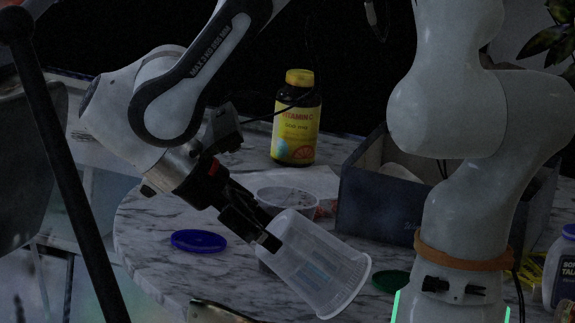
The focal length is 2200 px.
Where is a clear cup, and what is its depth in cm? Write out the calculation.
Location: (317, 274)
Opposite edges: (293, 290), (329, 232)
Size in pixels = √((329 - 293)² + (290 - 232)²) = 68 px
True size ≈ 9.7 cm
Distance from the camera = focal length · true size / size in pixels = 2200 · 9.7 / 68 = 313.8 cm
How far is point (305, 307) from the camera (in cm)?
324.6
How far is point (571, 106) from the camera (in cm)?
273.1
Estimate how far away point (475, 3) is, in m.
2.719
